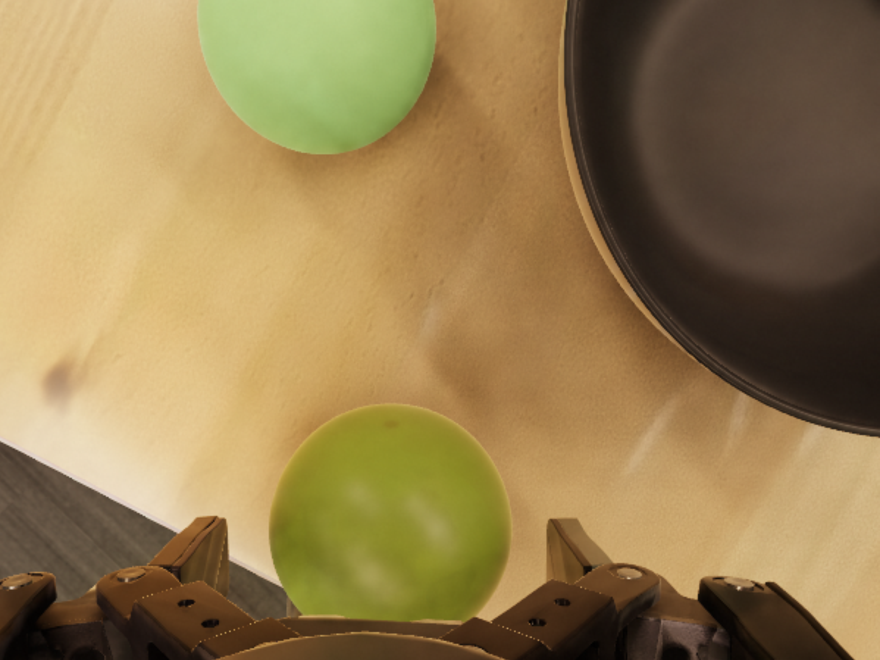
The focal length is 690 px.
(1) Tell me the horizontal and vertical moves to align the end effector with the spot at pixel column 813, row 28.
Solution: Right 0.128 m, then up 0.146 m.
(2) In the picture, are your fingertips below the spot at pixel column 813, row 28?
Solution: Yes.
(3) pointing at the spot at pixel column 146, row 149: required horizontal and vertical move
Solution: Left 0.075 m, then up 0.110 m.
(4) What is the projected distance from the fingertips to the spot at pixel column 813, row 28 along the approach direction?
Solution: Around 0.030 m.
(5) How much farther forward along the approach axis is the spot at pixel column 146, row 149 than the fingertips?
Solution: Around 0.027 m.
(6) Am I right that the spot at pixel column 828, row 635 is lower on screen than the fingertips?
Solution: Yes.
